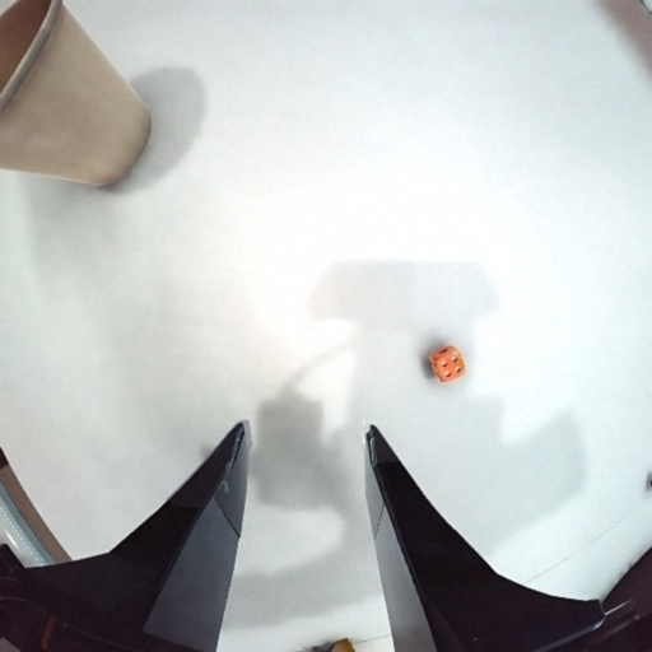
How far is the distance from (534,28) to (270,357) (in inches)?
9.90

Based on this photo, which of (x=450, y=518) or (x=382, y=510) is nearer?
(x=382, y=510)

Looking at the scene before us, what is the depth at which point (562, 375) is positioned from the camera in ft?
0.46

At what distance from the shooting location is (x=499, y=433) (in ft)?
0.48

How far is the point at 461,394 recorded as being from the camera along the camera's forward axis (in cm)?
14.4

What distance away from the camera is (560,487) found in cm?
14.8

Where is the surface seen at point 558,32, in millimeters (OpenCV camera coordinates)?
(149, -189, 114)

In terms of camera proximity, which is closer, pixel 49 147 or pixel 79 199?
pixel 49 147

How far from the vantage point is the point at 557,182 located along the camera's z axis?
0.13 metres

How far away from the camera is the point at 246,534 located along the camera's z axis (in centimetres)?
15.9

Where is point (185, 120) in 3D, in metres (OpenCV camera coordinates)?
(-0.071, -0.103, 0.134)

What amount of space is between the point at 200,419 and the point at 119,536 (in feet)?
0.43

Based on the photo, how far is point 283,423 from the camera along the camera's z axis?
0.490ft

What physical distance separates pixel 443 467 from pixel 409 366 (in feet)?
0.19

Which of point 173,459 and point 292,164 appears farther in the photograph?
point 173,459

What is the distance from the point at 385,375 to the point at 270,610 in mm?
189

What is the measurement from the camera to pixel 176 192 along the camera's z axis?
13.9 cm
